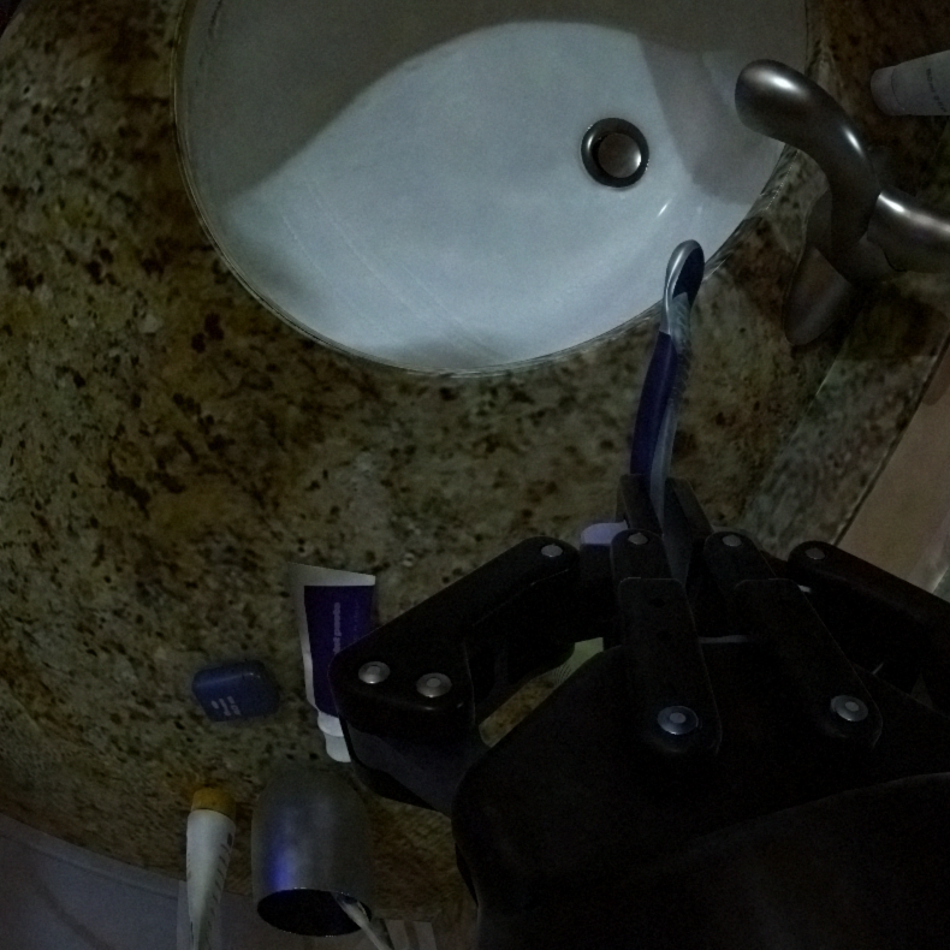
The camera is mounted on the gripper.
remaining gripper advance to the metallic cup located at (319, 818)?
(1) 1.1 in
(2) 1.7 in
(2)
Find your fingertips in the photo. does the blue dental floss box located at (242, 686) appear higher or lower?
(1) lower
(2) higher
(1)
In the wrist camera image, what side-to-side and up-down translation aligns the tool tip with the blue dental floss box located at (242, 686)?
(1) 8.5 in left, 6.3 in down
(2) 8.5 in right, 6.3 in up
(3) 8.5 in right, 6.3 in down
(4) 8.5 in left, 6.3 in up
(1)
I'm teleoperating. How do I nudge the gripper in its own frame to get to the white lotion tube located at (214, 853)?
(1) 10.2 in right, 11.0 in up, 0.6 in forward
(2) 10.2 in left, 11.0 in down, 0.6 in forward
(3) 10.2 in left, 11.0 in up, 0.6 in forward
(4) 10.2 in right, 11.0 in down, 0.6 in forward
(2)
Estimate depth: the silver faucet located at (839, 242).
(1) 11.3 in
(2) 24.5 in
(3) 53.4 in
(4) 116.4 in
(1)
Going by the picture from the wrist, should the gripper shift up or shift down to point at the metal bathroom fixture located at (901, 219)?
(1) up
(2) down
(1)
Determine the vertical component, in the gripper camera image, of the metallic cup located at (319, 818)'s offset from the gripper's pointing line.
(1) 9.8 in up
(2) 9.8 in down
(2)
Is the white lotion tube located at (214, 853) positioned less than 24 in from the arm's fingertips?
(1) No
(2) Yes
(2)
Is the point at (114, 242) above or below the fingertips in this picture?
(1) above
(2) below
(1)
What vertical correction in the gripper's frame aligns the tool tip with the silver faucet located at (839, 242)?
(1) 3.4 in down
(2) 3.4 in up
(2)
